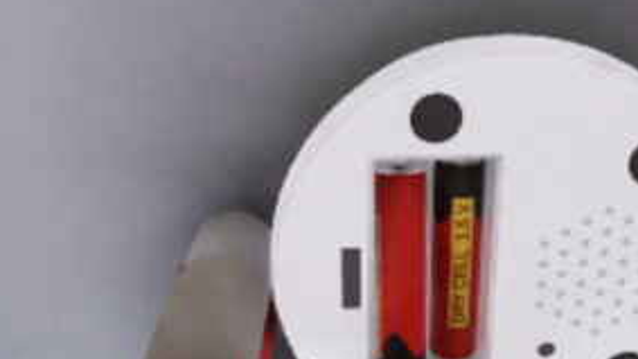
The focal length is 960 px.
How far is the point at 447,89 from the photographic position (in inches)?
6.62

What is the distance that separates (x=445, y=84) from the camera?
0.551 ft

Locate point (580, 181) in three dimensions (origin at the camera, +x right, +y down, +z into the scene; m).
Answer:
(0.047, 0.000, 0.176)

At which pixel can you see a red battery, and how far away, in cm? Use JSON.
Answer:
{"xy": [409, 281], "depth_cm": 18.2}

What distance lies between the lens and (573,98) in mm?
169

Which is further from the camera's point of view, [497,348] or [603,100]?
[497,348]

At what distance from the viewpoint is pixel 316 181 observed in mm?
175

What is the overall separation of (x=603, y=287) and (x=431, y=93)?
0.05 meters

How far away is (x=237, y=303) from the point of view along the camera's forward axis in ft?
0.62

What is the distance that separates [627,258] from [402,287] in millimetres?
43

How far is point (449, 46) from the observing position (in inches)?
6.75

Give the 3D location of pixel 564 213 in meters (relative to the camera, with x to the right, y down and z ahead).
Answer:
(0.045, 0.006, 0.179)

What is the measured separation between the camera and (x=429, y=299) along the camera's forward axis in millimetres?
196

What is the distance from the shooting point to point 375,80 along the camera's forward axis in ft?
0.57

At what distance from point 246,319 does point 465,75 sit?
64 mm

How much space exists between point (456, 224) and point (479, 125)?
0.87 inches
